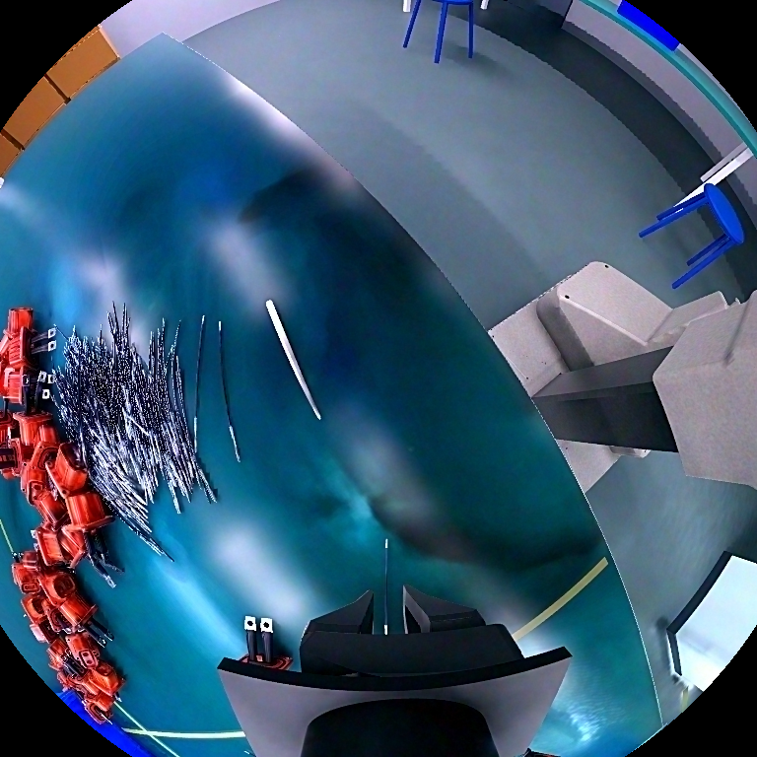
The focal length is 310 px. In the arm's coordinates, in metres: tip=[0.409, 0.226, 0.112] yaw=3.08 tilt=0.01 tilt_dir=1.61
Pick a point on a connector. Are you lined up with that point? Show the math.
Connector: pixel (264, 660)
Where the gripper would land: (387, 576)
Offset right in the picture ≈ -0.088 m
Offset up in the picture ≈ -0.078 m
Picture right, in the arm's axes = (cos(yaw), sin(yaw)) = (cos(3.08), sin(3.08)) = (-0.998, 0.062)
Picture up, in the arm's axes = (-sin(yaw), cos(yaw)) = (-0.062, -0.998)
Move = offset right × picture right + offset up × picture up = -0.088 × (-0.998, 0.062) + (-0.078) × (-0.062, -0.998) = (0.093, 0.072) m
New position = tip + move = (0.409, 0.226) + (0.093, 0.072) = (0.502, 0.298) m
Length of the move = √(0.093² + 0.072²) = 0.118 m
Lined up (within 0.02 m)? 0.118 ≥ 0.02, so no
